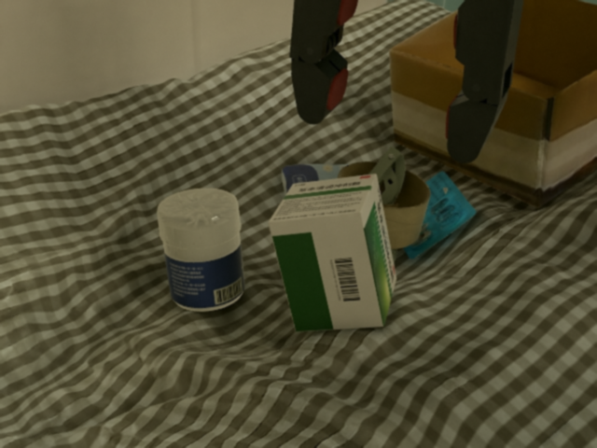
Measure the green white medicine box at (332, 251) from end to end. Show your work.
True size ~ 11.1 cm
Opposite edges: (319, 181), (347, 328)
Apparent size = sqrt((347 - 319)**2 + (328 - 181)**2) = 150 px
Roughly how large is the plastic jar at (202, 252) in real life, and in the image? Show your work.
True size ~ 9.7 cm
Opposite edges: (195, 188), (210, 310)
Apparent size = sqrt((210 - 195)**2 + (310 - 188)**2) = 123 px
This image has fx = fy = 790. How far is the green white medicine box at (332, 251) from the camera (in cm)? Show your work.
Distance = focal length * true size / apparent size = 790 * 11.1 / 150 = 58.5 cm
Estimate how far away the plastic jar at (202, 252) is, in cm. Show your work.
Distance = focal length * true size / apparent size = 790 * 9.7 / 123 = 62.3 cm
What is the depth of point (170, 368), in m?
0.55
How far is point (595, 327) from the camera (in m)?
0.54
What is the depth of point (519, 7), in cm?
55.5
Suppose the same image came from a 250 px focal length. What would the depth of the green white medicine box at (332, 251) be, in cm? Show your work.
Distance = focal length * true size / apparent size = 250 * 11.1 / 150 = 18.5 cm
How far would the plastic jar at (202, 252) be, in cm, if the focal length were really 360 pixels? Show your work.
Distance = focal length * true size / apparent size = 360 * 9.7 / 123 = 28.4 cm
